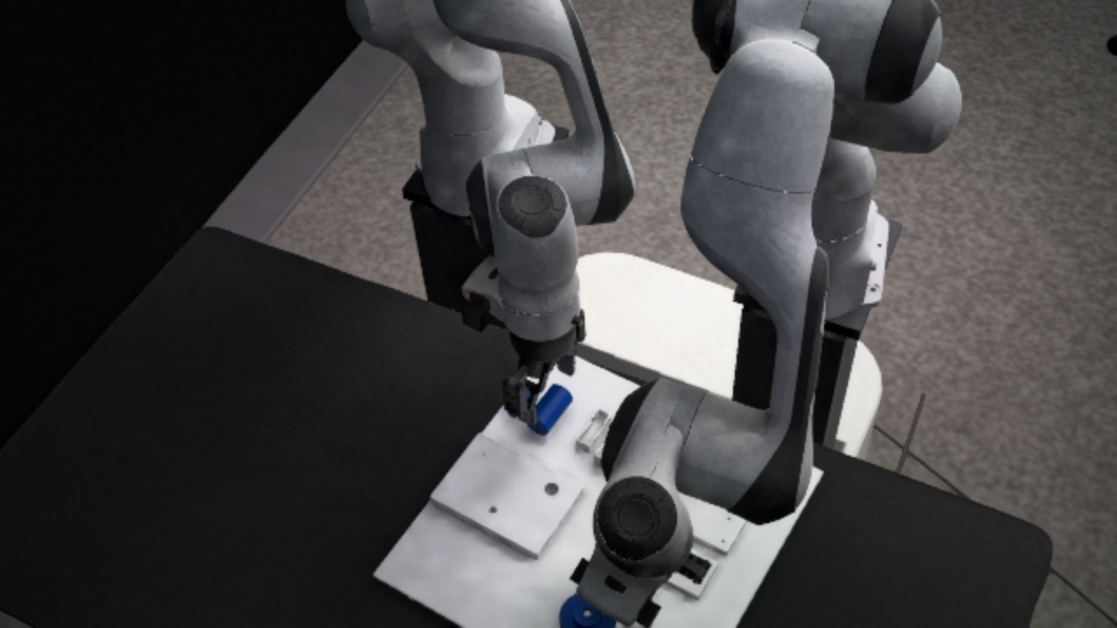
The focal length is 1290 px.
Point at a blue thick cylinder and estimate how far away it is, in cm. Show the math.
Position in the image: (547, 405)
Edge pixels: (533, 430), (565, 388)
Size in pixels = √((565 − 533)² + (430 − 388)²) = 53 px
True size ≈ 6.5 cm
Depth = focal length × true size ÷ size in pixels = 1290 × 6.5 ÷ 53 = 158.2 cm
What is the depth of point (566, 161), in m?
1.376
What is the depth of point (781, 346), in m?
1.116
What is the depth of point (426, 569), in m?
1.474
